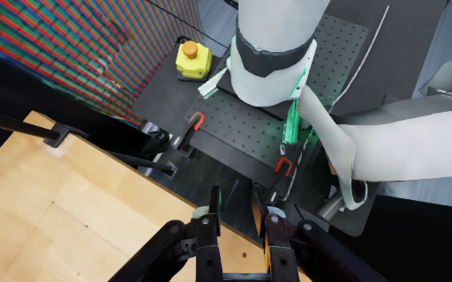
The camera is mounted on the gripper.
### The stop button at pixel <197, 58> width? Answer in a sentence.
I'd put it at 0.088 m.

